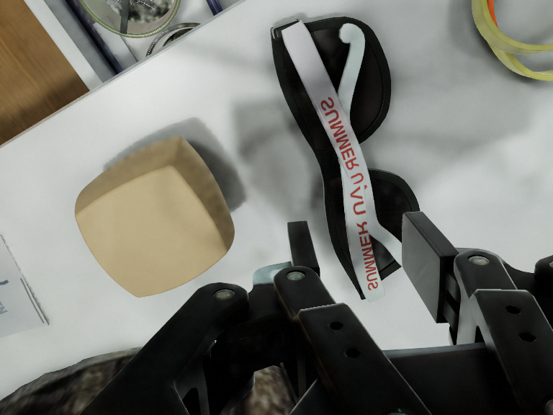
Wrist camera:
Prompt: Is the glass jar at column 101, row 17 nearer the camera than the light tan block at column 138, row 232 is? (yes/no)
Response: no

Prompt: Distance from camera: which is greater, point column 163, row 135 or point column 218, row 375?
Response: The more distant is point column 163, row 135.

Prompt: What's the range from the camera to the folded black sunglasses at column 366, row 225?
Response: Somewhere near 230 mm.

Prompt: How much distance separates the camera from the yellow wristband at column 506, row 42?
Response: It's about 208 mm away.

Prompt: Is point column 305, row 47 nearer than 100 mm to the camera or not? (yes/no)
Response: no

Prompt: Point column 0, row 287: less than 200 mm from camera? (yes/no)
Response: no

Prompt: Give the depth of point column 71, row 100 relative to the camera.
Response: The depth is 943 mm.

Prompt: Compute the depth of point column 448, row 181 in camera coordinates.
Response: 257 mm.

